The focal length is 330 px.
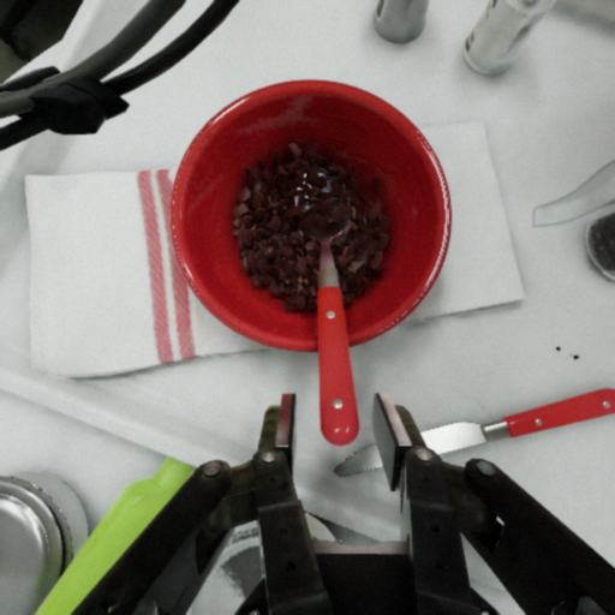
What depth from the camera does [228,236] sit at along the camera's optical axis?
235 millimetres

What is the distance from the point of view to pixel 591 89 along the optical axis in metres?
0.27

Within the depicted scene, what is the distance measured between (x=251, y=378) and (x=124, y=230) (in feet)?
0.46

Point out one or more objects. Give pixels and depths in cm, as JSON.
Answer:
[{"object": "dark brown chunks", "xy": [364, 243], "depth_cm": 22.9}, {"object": "red-handled knife", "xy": [518, 427], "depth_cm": 23.0}, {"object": "white shaker", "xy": [483, 51], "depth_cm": 25.6}, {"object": "red-handled spoon", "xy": [344, 416], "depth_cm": 14.7}]

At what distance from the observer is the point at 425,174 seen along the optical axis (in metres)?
0.20

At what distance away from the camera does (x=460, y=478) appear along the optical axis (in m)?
0.11

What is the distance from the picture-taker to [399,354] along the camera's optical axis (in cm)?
24.5

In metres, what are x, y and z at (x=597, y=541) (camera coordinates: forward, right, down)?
(0.234, 0.203, 0.164)

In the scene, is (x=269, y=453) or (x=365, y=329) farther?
(x=365, y=329)

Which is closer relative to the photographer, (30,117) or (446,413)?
(30,117)

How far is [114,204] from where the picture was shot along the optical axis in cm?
23.8

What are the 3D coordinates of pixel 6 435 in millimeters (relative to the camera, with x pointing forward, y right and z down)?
(238, -215, 91)

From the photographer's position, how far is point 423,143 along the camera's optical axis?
198 millimetres

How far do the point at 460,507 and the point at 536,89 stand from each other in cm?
32.3

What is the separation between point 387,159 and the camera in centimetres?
22.0

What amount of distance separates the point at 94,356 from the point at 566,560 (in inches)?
10.07

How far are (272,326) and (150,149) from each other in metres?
0.18
